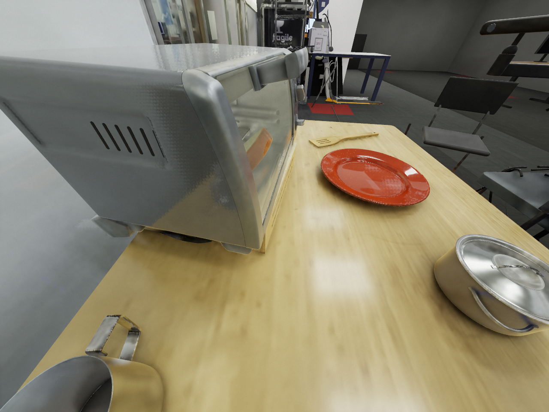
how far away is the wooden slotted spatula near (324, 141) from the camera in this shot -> 63.3 cm.
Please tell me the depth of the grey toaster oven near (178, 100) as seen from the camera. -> 11.7 cm.
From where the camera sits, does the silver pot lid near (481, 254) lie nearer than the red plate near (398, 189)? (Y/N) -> Y.
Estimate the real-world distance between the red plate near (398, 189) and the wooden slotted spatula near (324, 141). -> 29.7 cm.
